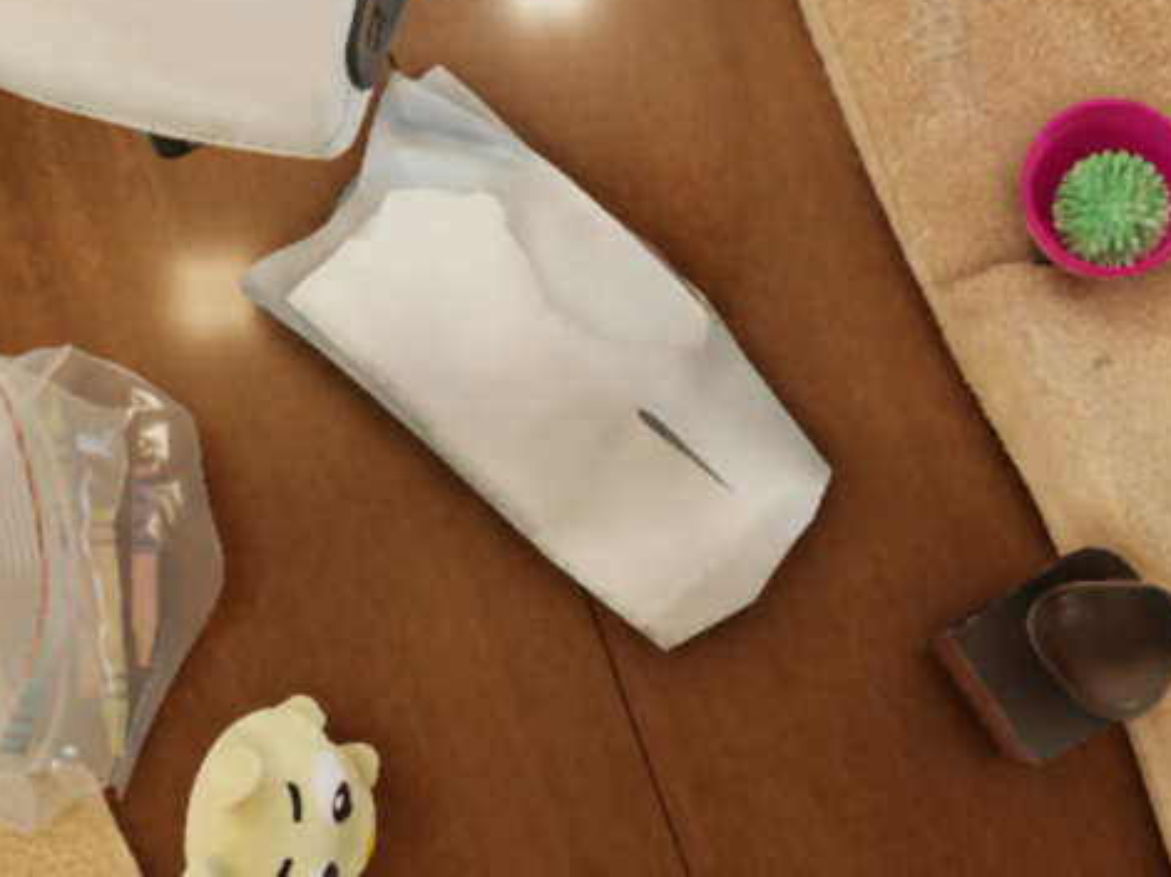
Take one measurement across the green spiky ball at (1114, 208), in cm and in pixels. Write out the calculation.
Actual size ≈ 3.7 cm
Edges: (1054, 219), (1168, 200)
Apparent size = √((1168 - 1054)² + (219 - 200)²) = 116 px
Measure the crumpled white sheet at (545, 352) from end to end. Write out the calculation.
Actual size ≈ 18.8 cm
Edges: (350, 183), (781, 558)
Apparent size = √((781 - 350)² + (558 - 183)²) = 571 px
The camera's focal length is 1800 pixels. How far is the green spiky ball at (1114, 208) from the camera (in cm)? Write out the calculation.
Distance = focal length · actual size / apparent size = 1800 · 3.7 / 116 = 57.4 cm
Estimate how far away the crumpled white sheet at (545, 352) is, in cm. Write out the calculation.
Distance = focal length · actual size / apparent size = 1800 · 18.8 / 571 = 59.3 cm
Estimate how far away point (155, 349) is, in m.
0.61
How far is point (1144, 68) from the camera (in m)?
0.63
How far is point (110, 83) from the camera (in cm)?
25.7
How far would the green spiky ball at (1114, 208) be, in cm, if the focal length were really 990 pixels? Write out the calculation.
Distance = focal length · actual size / apparent size = 990 · 3.7 / 116 = 31.6 cm
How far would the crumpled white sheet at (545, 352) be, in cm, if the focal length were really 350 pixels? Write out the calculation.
Distance = focal length · actual size / apparent size = 350 · 18.8 / 571 = 11.5 cm
